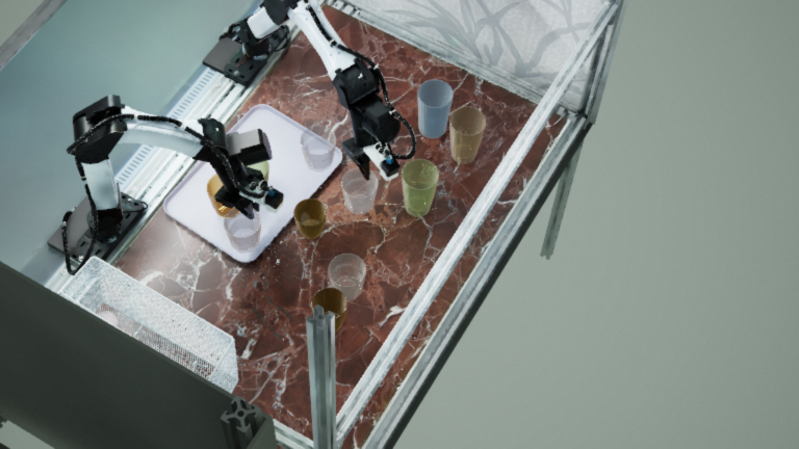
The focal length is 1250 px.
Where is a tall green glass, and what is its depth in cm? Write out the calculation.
Location: (420, 183)
Edge pixels: (402, 188), (435, 188)
Span in pixels = 435 - 402 = 33 px
Real span: about 7.4 cm
Distance from the camera = focal length * real span / span in pixels = 1250 * 7.4 / 33 = 280.3 cm
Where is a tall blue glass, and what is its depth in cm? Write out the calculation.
Location: (438, 95)
Edge pixels: (435, 78), (435, 138)
Span in pixels = 138 - 78 = 60 px
Real span: about 15.0 cm
Distance from the camera = focal length * real span / span in pixels = 1250 * 15.0 / 60 = 312.5 cm
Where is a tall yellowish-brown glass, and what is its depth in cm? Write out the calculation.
Location: (466, 117)
Edge pixels: (450, 135), (482, 135)
Span in pixels = 482 - 450 = 32 px
Real span: about 7.3 cm
Distance from the camera = focal length * real span / span in pixels = 1250 * 7.3 / 32 = 285.2 cm
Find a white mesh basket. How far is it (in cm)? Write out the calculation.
Location: (231, 372)
Edge pixels: (75, 274), (237, 367)
Span in pixels = sqrt((237 - 75)^2 + (367 - 274)^2) = 187 px
Real span: about 35.9 cm
Distance from the camera = focal length * real span / span in pixels = 1250 * 35.9 / 187 = 240.0 cm
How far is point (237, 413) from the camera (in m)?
1.667
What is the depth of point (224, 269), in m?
2.825
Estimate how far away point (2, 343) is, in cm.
217.2
